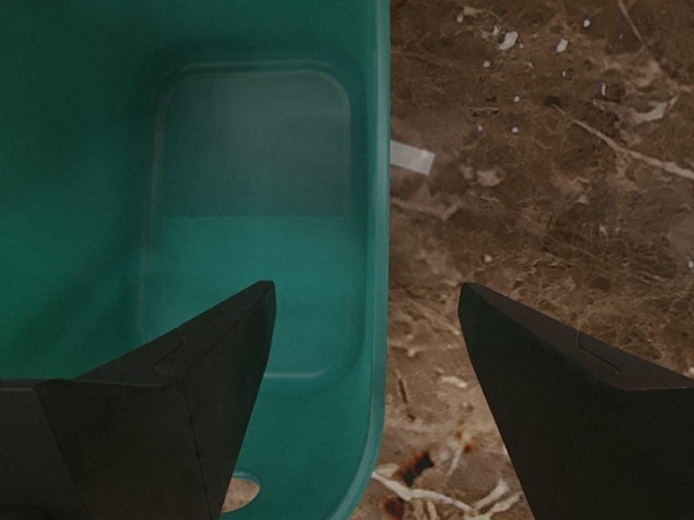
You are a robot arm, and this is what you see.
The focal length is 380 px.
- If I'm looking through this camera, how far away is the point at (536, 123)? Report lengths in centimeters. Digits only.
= 24.8
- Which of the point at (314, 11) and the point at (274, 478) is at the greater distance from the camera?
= point at (314, 11)
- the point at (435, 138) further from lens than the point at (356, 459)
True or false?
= True.
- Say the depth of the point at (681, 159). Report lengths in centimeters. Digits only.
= 24.1
